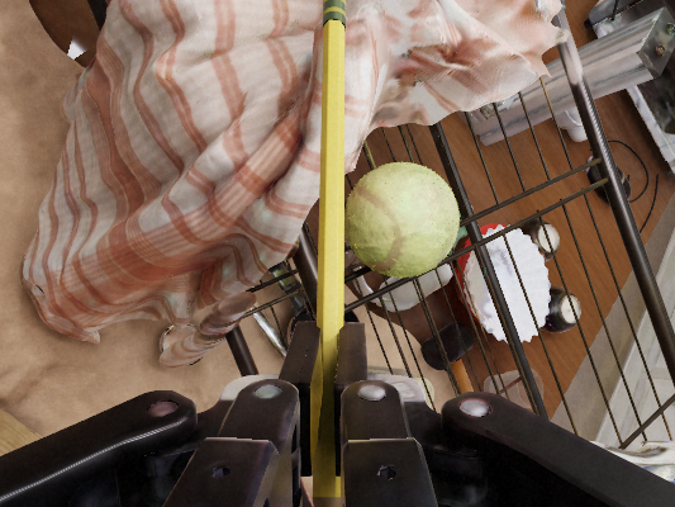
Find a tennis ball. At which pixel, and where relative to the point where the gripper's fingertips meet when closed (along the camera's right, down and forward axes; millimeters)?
(414, 208), offset (41, -51, 132)

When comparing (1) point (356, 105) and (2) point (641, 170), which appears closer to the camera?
(1) point (356, 105)

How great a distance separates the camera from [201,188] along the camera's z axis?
0.982 feet

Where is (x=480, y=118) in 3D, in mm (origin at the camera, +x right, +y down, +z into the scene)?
(203, -192, 797)

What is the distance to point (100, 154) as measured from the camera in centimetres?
38.0

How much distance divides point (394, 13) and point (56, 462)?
24.2cm

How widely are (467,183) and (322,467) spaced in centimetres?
72.3

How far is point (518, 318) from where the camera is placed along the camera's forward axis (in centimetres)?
75.4

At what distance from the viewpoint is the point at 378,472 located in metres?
0.08

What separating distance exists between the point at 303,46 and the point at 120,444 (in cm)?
24.2

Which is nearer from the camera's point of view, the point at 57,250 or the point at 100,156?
the point at 100,156

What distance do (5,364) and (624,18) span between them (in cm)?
99.8

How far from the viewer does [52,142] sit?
0.55 metres

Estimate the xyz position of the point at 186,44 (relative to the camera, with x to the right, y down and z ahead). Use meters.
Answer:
(-0.076, -0.105, 0.288)

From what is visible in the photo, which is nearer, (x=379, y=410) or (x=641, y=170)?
(x=379, y=410)

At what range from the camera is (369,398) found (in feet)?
0.34

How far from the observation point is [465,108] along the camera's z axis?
33.5 centimetres

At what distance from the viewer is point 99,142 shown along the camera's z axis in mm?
379
